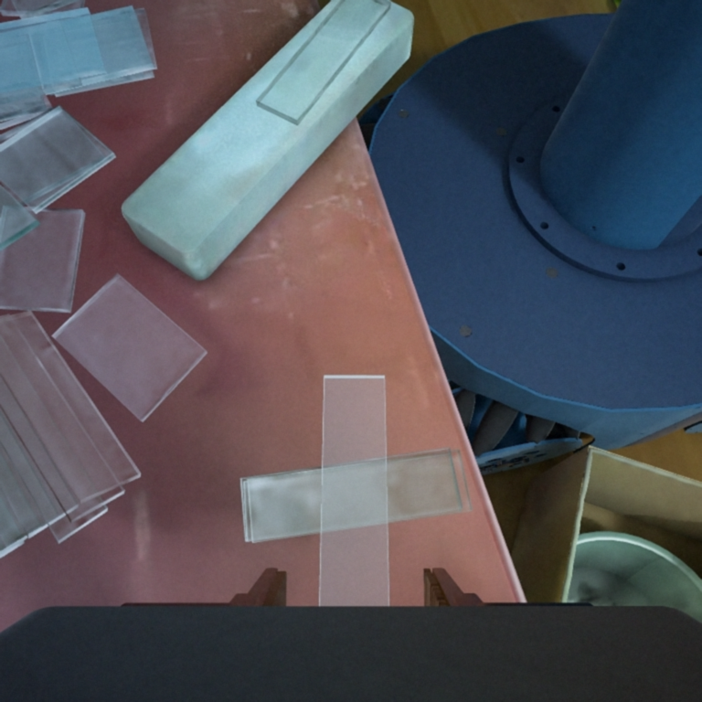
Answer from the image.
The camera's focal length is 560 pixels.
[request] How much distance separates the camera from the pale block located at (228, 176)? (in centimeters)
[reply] I'd estimate 27 cm.
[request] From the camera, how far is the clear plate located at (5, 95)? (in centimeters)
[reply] It's about 30 cm away.
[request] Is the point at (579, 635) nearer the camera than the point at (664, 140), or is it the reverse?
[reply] The point at (579, 635).
